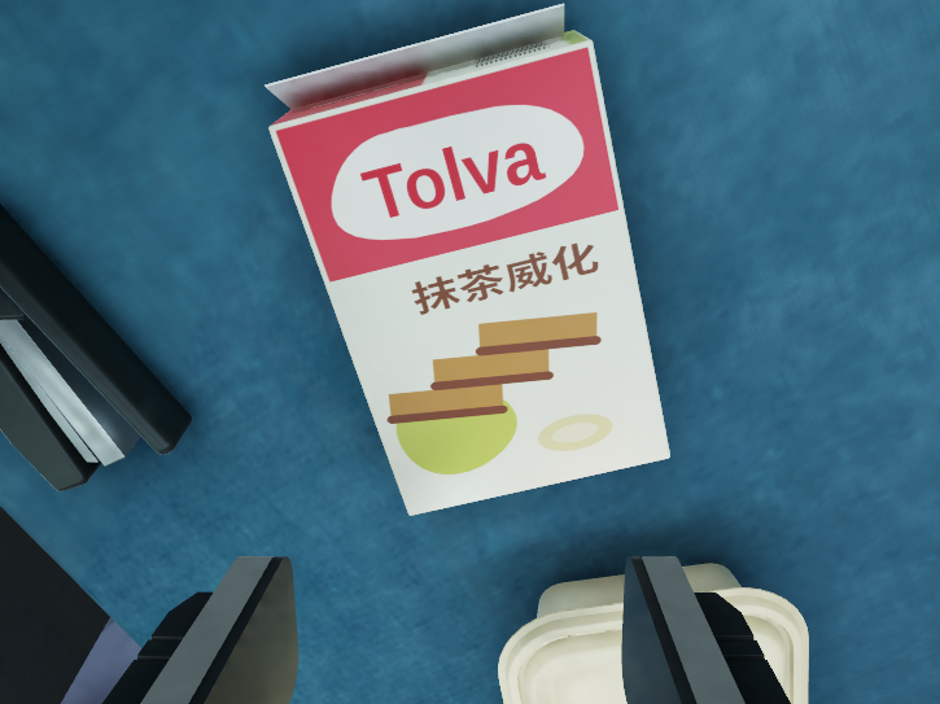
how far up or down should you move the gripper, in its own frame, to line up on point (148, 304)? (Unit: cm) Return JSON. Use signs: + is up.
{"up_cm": 0.6}
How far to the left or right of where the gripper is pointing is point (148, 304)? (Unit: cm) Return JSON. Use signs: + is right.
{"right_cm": -13.1}
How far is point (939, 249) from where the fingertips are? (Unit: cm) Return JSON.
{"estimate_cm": 27.9}
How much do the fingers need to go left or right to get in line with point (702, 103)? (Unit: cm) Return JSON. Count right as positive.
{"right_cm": 7.9}
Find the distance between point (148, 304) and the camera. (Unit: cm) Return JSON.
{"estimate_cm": 31.9}
